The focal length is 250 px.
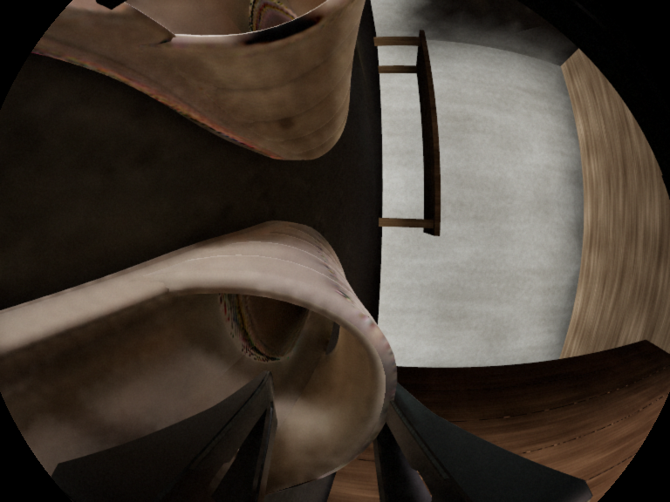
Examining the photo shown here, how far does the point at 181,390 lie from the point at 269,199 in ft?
0.437

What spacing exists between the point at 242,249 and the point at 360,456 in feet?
2.275

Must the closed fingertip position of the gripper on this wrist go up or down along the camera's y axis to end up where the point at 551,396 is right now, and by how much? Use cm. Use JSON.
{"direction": "down", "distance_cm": 48.9}

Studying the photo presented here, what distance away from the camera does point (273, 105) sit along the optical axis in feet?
0.261

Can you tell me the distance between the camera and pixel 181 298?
2.79 inches

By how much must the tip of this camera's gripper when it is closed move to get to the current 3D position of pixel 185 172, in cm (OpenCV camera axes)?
(-6.0, -8.7, 0.5)

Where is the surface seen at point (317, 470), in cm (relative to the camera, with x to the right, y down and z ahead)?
(-0.7, 8.7, 7.3)

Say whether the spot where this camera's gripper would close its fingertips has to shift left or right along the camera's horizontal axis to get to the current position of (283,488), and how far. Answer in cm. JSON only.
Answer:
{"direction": "left", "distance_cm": 1.7}

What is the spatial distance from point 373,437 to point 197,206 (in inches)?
4.63

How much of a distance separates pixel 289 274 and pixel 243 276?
0.012 m

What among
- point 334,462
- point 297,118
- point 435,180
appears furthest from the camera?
point 435,180

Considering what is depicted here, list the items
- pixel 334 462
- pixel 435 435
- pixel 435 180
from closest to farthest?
pixel 435 435 → pixel 334 462 → pixel 435 180

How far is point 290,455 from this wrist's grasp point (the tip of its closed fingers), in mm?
45

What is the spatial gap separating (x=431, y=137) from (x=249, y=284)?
1863mm

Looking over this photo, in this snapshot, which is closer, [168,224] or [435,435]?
[435,435]

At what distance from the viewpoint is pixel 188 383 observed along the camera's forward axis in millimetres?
70

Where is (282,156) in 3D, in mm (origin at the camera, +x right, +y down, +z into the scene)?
(-34, -61, 151)

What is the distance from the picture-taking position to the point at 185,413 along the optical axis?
6.5 cm

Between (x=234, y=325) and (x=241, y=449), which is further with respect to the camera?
(x=234, y=325)

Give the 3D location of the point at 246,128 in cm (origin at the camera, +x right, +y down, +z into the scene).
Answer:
(-3.9, -5.4, 9.6)

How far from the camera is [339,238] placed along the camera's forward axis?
1.317ft

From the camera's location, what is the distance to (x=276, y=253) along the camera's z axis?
0.083 metres

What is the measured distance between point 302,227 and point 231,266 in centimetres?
9.3

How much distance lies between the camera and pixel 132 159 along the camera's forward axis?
0.064 metres

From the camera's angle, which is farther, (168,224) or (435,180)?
(435,180)

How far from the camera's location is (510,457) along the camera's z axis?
28mm

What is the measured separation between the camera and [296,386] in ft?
0.487
